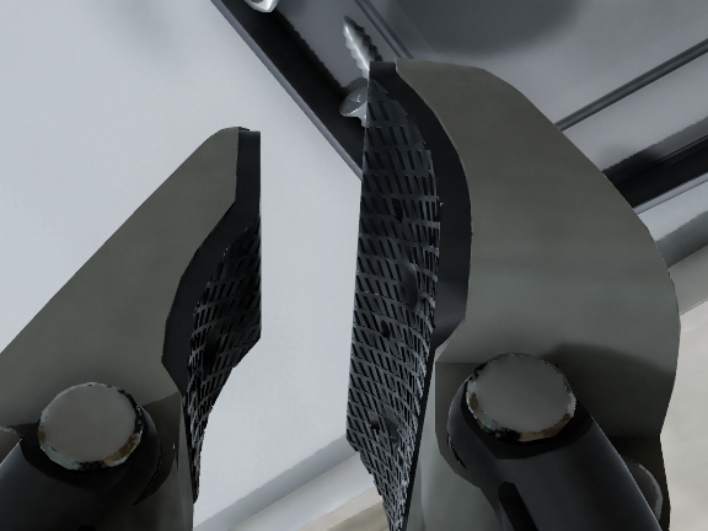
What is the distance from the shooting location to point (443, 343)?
3.54 inches

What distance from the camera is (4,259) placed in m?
0.22

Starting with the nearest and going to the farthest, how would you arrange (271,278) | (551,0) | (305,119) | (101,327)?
(101,327) → (551,0) → (305,119) → (271,278)

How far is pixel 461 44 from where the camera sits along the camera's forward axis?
6.58 inches

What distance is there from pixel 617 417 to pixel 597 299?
13 millimetres

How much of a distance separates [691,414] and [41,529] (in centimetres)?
14.0

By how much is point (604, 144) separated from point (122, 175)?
8.8 cm

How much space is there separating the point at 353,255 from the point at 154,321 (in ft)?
0.35

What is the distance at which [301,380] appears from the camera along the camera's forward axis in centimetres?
22.7

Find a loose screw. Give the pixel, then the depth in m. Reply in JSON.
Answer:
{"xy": [364, 55], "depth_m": 0.173}

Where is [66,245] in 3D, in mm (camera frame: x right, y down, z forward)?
(-57, -4, 218)

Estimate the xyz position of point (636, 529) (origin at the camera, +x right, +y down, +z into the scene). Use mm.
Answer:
(19, 17, 74)

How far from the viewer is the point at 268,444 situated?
0.788 feet

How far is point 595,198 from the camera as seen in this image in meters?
0.09

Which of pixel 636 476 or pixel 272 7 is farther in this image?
pixel 272 7

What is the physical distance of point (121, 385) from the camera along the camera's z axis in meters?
0.10

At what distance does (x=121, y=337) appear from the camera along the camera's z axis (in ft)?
0.33
